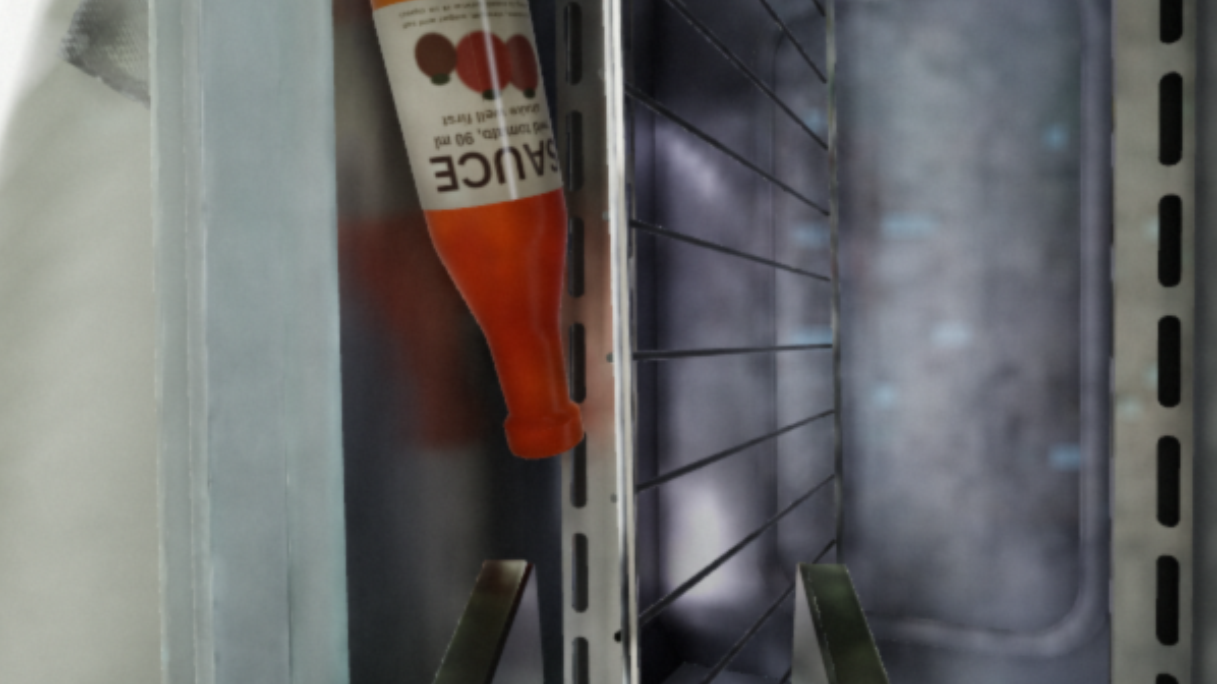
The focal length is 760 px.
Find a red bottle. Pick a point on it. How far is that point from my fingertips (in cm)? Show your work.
Where the fingertips would meet: pixel (668, 617), depth ≈ 11.2 cm
Red bottle: pixel (481, 214), depth ≈ 14.7 cm
Ahead = object depth - fingertip depth = 14.7 - 11.2 = 3.5 cm
Right of the fingertips ≈ -3.7 cm
Down from the fingertips ≈ -6.6 cm
Distance = √(ahead² + right² + down²) = √(3.5² + (-3.7)² + (-6.6)²) = 8.3 cm
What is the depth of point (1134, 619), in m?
0.17
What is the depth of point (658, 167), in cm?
26.2
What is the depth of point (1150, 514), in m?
0.16
